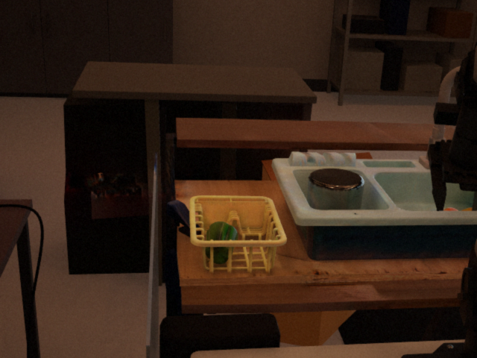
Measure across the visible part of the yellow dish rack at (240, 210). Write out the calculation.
Real size ~ 13.2 cm
Opposite edges: (190, 234), (285, 234)
Size in the image = 285 - 190 = 95 px
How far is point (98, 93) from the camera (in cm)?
202.6
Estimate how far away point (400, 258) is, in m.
1.001
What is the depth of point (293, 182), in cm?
105.2
